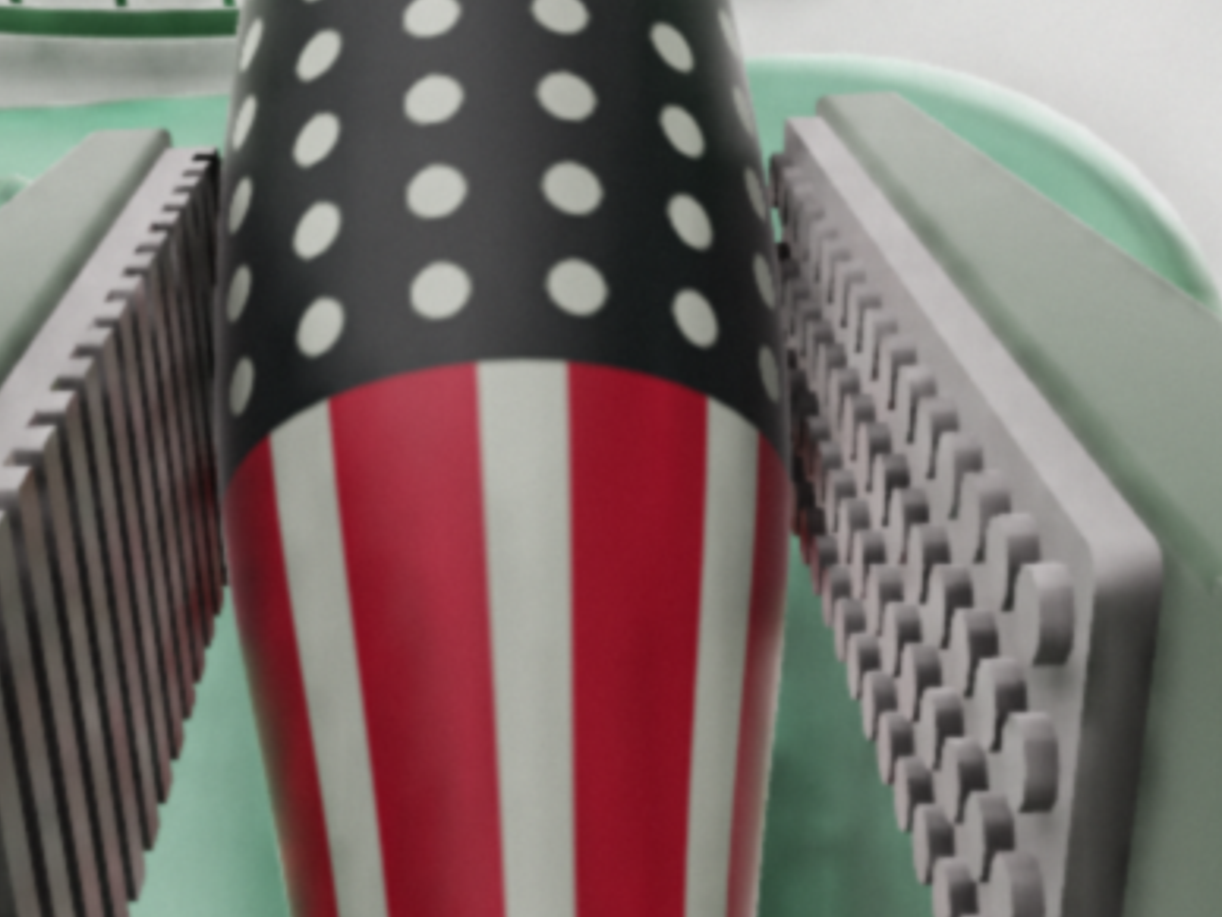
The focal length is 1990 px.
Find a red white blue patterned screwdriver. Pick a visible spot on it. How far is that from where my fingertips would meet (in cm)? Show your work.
Where the fingertips would meet: at (499, 319), depth ≈ 12.0 cm
Red white blue patterned screwdriver: at (527, 376), depth ≈ 9.7 cm
Forward = object depth - fingertip depth = 9.7 - 12.0 = -2.3 cm
Right of the fingertips ≈ 0.1 cm
Down from the fingertips ≈ 0.8 cm
Distance = sqrt(forward^2 + right^2 + down^2) = sqrt((-2.3)^2 + 0.1^2 + 0.8^2) = 2.4 cm
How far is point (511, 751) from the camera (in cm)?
9.2
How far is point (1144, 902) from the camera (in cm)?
6.0
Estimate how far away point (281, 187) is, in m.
0.107
